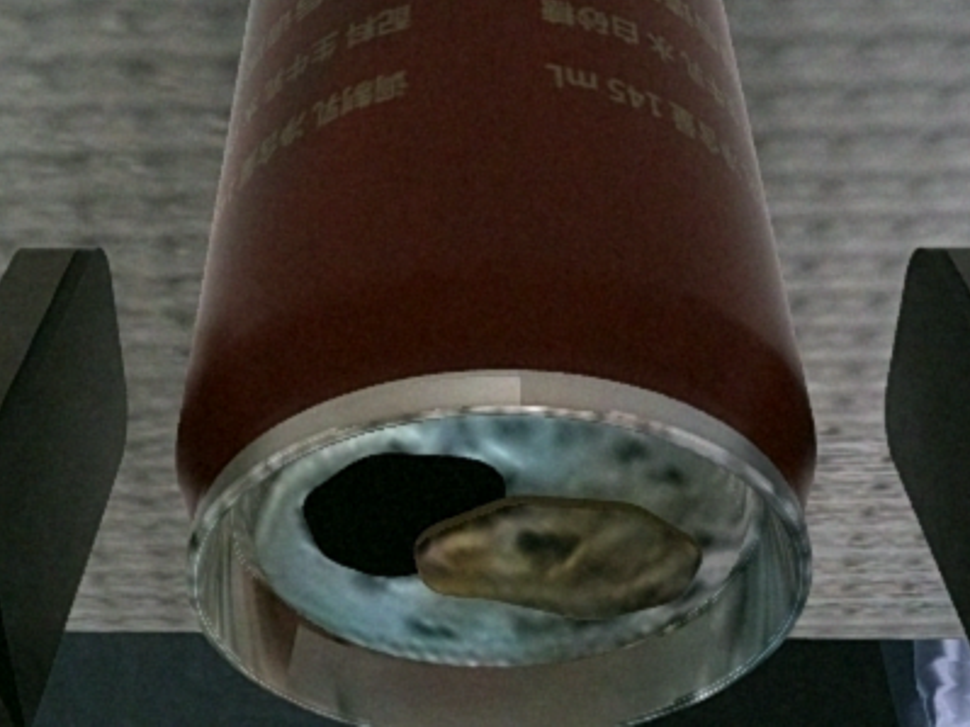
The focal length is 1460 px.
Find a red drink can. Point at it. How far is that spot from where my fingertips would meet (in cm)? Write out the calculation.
Where the fingertips would meet: at (506, 327), depth ≈ 13.4 cm
Red drink can: at (467, 482), depth ≈ 11.0 cm
Forward = object depth - fingertip depth = 11.0 - 13.4 = -2.4 cm
Right of the fingertips ≈ -0.4 cm
Down from the fingertips ≈ 1.0 cm
Straight-line distance = √(forward² + right² + down²) = √((-2.4)² + (-0.4)² + 1.0²) = 2.6 cm
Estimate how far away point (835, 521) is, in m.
0.260
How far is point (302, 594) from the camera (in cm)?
12.1
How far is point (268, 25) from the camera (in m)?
0.139
